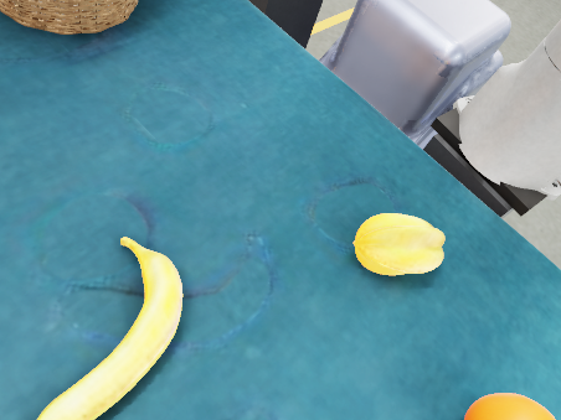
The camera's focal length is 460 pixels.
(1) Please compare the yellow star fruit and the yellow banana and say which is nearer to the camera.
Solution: yellow banana
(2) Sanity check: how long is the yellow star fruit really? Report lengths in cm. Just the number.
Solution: 9.5
